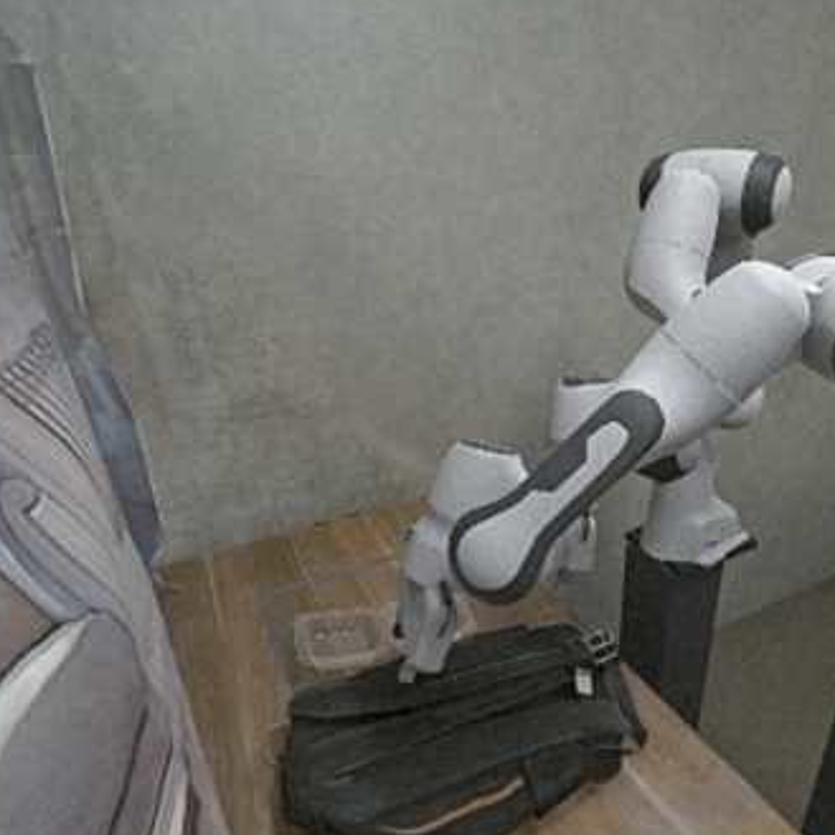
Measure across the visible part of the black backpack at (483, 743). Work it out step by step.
Real size ≈ 48.3 cm
Edge pixels: (279, 810), (631, 696)
Apparent size = sqrt((631 - 279)^2 + (810 - 696)^2) = 370 px
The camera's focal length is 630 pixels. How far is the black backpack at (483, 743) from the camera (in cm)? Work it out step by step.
Depth = focal length * real size / apparent size = 630 * 48.3 / 370 = 82.2 cm
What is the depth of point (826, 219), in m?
1.846
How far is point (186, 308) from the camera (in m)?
1.169
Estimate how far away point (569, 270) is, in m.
1.514
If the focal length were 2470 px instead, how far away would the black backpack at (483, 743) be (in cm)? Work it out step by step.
Depth = focal length * real size / apparent size = 2470 * 48.3 / 370 = 322.4 cm
